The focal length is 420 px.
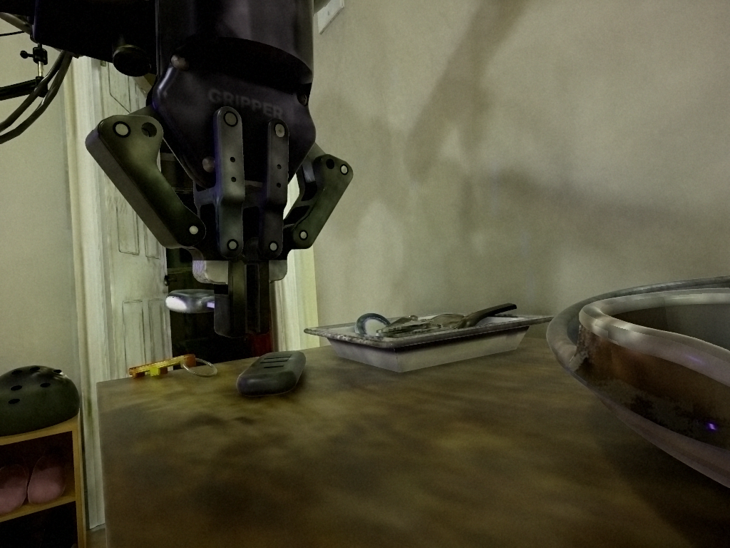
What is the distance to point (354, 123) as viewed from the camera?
646 mm

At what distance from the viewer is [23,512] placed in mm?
1141

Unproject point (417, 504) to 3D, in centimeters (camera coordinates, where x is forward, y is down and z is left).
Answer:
(11.7, 6.4, -1.5)

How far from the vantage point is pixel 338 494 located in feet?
0.411

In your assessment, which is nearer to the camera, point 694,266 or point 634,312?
point 634,312

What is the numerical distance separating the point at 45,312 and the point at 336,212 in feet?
4.462

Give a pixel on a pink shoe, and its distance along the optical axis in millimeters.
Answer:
(46, 491), 1187 millimeters

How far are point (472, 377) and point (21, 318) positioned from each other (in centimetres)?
173.2

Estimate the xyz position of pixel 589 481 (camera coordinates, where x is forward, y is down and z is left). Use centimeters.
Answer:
(12.3, 6.1, -6.6)

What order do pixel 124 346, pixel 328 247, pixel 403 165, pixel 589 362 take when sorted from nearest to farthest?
pixel 589 362, pixel 403 165, pixel 328 247, pixel 124 346

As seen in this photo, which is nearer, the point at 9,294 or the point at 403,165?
the point at 403,165

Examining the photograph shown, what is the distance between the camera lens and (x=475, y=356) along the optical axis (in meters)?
0.318

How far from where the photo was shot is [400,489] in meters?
0.126

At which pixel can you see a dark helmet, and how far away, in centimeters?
(53, 397), 122.9 centimeters

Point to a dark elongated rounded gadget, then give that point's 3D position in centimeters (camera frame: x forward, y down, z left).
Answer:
[265,369], at (26.1, 5.9, 6.2)

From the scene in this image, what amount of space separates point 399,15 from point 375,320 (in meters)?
0.415

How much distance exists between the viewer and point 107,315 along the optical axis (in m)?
1.687

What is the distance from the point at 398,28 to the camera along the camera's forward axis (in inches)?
21.59

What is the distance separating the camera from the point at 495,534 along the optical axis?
101 mm

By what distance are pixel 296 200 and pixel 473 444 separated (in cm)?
16.2
